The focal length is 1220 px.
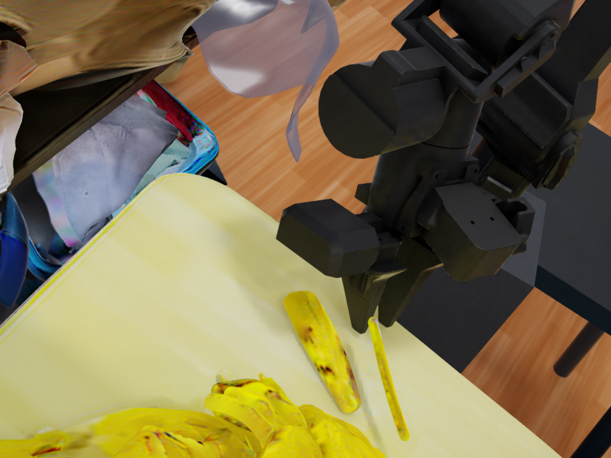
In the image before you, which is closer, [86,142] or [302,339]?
[302,339]

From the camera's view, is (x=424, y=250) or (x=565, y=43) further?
(x=565, y=43)

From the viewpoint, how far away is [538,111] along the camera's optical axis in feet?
3.18

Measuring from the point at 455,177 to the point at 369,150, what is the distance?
0.11 m

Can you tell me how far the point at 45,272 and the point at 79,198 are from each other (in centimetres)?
6.9

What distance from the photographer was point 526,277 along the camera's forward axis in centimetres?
104.4

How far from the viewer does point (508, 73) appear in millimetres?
748

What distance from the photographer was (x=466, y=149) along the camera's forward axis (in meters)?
0.81

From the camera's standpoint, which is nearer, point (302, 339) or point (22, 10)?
point (22, 10)

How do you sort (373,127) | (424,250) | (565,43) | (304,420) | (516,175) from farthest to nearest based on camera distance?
1. (516,175)
2. (565,43)
3. (424,250)
4. (373,127)
5. (304,420)

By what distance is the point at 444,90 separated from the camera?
754 millimetres

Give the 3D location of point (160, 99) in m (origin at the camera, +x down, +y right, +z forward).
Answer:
(-0.133, -0.148, 1.248)

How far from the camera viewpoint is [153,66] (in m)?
0.85

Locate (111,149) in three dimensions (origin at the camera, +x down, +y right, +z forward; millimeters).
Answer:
(-69, -167, 1053)

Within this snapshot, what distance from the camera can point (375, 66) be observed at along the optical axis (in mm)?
717

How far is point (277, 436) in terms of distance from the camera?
2.083ft

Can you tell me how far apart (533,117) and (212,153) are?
0.37 metres

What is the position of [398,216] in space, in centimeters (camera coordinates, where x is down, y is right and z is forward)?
(-0.8, 6.3, 81.7)

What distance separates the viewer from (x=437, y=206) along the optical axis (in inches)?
31.23

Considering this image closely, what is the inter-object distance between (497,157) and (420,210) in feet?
0.82

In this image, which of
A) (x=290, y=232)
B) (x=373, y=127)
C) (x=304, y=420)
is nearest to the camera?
(x=304, y=420)

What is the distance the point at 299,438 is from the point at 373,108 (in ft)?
0.67

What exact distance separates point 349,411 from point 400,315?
28.5cm
